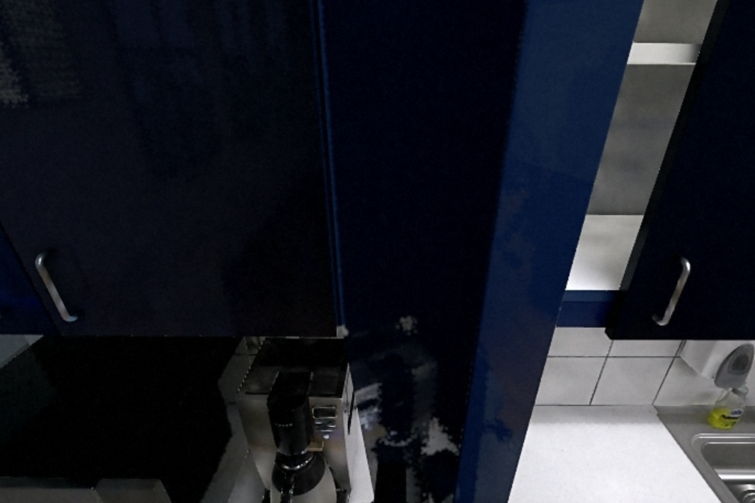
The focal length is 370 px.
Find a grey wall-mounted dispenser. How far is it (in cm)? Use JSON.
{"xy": [740, 359], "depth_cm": 95.5}
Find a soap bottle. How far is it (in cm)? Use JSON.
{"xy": [722, 408], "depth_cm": 108.2}
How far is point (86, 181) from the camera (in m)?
0.47
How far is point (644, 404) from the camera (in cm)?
118.9
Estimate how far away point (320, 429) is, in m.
0.78
